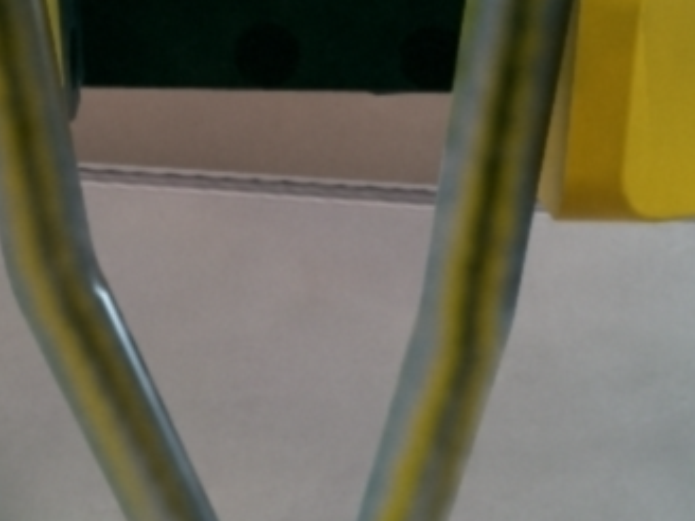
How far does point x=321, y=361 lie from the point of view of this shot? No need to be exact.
0.59m

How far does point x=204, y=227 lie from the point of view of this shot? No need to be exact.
0.68m

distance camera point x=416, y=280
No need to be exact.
0.64m

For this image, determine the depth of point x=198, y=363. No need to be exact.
0.59m

